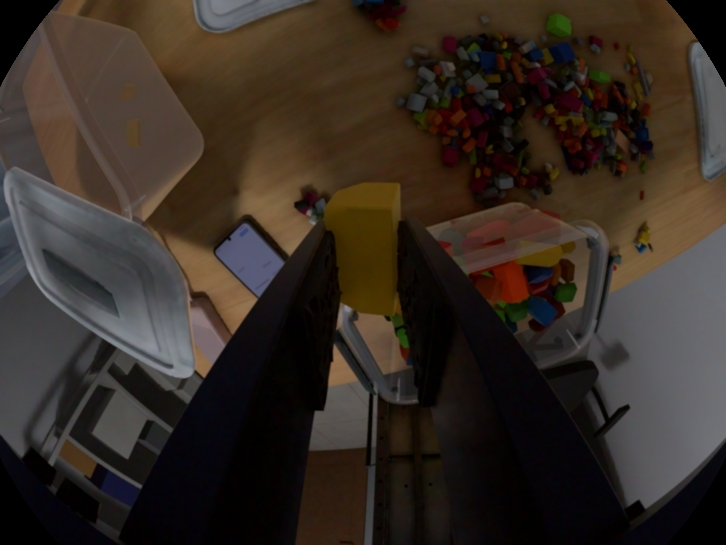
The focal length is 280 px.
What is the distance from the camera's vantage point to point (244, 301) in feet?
1.290

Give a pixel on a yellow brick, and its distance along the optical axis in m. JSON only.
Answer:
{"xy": [372, 222], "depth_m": 0.073}

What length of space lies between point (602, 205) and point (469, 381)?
16.05 inches

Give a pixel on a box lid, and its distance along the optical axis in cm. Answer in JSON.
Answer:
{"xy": [159, 322], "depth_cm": 20.1}

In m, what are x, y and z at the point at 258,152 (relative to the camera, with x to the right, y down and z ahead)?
(-0.114, -0.132, 0.275)

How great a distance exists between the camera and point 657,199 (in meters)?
0.251

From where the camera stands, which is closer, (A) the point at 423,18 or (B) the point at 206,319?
(A) the point at 423,18

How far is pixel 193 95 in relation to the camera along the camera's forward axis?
23.4 centimetres

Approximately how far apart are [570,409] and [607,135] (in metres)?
1.461

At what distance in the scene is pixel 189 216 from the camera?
1.049 ft

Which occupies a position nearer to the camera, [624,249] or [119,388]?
[624,249]

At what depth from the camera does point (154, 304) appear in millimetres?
186

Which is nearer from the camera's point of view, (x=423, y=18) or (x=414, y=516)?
(x=423, y=18)

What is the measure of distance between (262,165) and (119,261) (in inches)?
7.20

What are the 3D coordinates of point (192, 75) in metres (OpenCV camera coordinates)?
(-0.193, -0.222, 0.221)

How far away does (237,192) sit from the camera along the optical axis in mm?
302

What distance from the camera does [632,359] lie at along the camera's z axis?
924mm

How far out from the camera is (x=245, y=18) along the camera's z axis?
0.614 ft

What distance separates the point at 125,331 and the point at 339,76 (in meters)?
0.340
